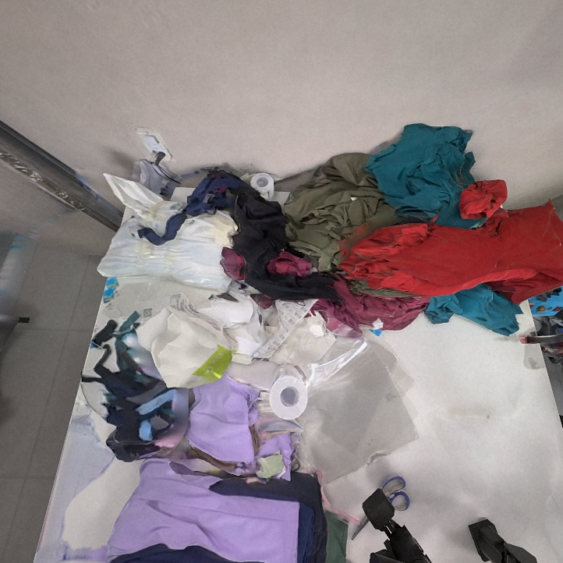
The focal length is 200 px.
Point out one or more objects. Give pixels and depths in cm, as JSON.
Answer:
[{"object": "clear plastic bags", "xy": [350, 379], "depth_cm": 61.6}, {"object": "olive green garment", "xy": [338, 220], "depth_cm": 62.7}, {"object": "teal garment", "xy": [493, 310], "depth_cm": 63.4}, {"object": "red garment", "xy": [433, 262], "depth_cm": 51.6}]

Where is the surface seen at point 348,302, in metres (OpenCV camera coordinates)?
(0.217, 0.068, 0.648)

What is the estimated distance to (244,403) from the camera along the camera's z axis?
56.2 centimetres

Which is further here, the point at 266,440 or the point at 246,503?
the point at 266,440

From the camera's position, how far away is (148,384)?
0.583 meters

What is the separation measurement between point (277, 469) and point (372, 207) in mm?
775

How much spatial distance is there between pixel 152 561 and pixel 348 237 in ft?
2.956

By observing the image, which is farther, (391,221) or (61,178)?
(61,178)

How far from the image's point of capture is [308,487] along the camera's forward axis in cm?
52.7

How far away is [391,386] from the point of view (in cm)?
61.9

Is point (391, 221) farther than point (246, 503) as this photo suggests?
Yes

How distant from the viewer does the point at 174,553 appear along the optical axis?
434 millimetres

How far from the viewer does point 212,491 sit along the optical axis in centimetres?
47.9

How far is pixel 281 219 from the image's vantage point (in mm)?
667

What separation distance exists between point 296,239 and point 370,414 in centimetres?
58.4

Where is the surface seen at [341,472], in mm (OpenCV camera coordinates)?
(168, 537, 562)

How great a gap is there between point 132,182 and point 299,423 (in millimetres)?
890

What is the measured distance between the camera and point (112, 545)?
42.7 centimetres
